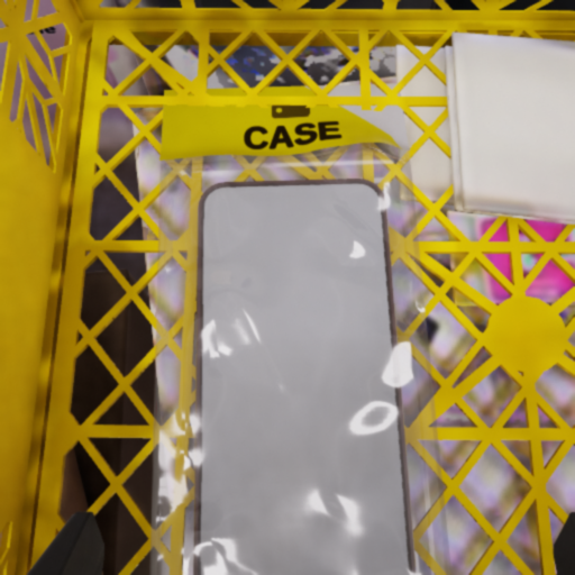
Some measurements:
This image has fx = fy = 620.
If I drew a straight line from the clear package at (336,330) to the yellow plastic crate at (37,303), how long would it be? Approximately 11.2 centimetres.
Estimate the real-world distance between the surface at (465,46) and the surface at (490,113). Close to 3.3 centimetres.
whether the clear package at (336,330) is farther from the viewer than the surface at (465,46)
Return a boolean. False
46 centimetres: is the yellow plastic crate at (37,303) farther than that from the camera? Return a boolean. False
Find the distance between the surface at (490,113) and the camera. Maybe 25.3 centimetres.
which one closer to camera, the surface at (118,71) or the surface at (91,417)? The surface at (91,417) is closest.
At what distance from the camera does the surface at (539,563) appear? About 22.1 centimetres from the camera.
